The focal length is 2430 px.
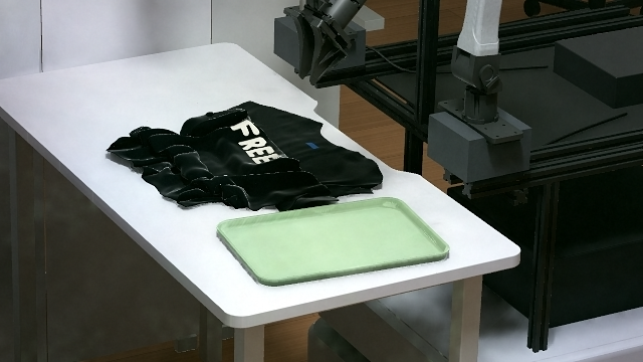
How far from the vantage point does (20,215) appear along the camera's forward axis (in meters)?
5.14

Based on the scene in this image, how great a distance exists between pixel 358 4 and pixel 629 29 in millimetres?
1112

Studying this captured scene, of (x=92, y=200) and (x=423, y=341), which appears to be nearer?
(x=92, y=200)

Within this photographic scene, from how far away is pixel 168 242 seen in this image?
4397 mm

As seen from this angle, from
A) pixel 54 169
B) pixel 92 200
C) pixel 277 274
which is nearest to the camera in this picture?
pixel 277 274

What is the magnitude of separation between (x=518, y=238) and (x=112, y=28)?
3.211 feet

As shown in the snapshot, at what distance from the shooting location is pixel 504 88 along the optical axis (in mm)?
5065

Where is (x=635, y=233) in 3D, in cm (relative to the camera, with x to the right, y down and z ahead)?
(65.2, 10.9, 505.4)

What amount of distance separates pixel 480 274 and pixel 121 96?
1.02 meters

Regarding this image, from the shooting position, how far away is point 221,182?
457.0 centimetres

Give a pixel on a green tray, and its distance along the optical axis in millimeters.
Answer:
(385, 246), 4401 millimeters

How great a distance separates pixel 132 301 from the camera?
5492mm

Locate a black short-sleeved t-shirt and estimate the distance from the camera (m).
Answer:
(288,176), 4.599 m

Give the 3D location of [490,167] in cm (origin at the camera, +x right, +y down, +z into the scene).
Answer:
(31.6, -2.5, 454.3)

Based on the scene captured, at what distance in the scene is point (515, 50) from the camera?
526.3cm

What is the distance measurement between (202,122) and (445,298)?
68.8 centimetres

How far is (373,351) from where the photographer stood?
508.3 cm

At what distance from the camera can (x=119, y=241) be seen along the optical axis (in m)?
5.41

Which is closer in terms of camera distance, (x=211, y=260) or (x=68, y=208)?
(x=211, y=260)
